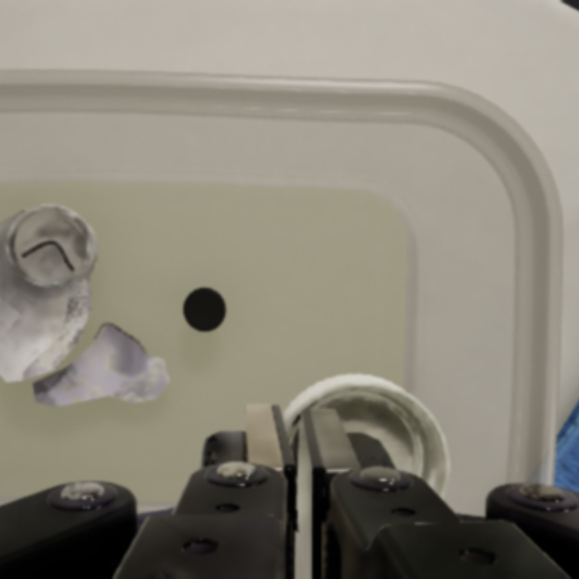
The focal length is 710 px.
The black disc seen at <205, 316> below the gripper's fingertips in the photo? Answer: No.
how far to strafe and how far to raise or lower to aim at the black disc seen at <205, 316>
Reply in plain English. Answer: 0.7 inches left and 0.9 inches up should do it.
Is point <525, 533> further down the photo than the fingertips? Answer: Yes.
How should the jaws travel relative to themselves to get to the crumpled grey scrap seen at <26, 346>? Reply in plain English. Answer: The move is 2.4 inches left, 0.6 inches up and 1.5 inches forward.
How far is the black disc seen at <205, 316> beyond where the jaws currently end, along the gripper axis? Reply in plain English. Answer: The black disc seen at <205, 316>: 1.6 inches.
